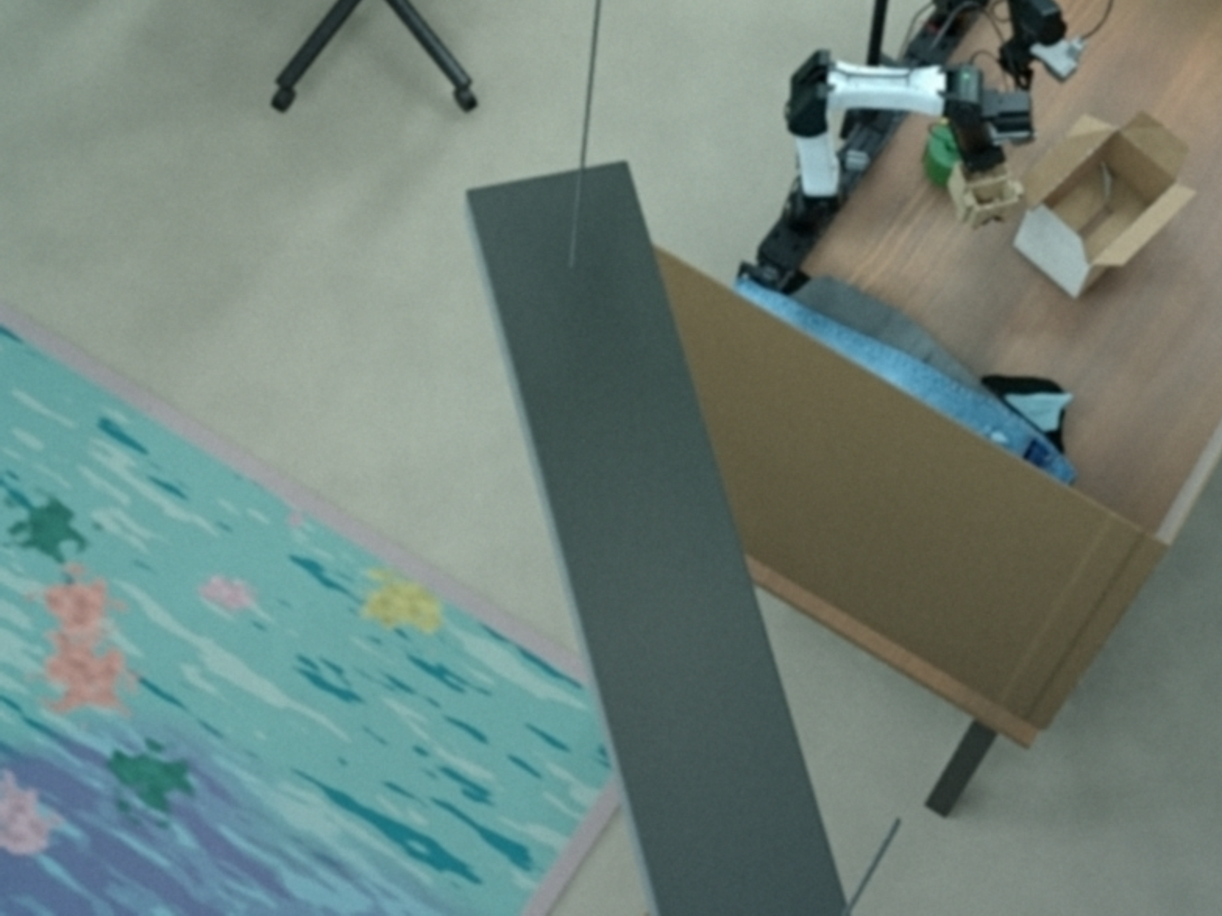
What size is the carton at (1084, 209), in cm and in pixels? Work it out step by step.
Real size ≈ 32.3 cm
Edges: (1034, 261), (1166, 126)
Apparent size = √((1166 − 1034)² + (261 − 126)²) = 189 px
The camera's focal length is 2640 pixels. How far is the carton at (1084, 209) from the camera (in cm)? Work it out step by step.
Distance = focal length × real size ÷ apparent size = 2640 × 32.3 ÷ 189 = 451.2 cm
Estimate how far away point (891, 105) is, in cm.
413.7
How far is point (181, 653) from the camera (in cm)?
484.8
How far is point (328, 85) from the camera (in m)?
5.395
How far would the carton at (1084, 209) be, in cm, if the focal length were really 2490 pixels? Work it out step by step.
Distance = focal length × real size ÷ apparent size = 2490 × 32.3 ÷ 189 = 425.5 cm
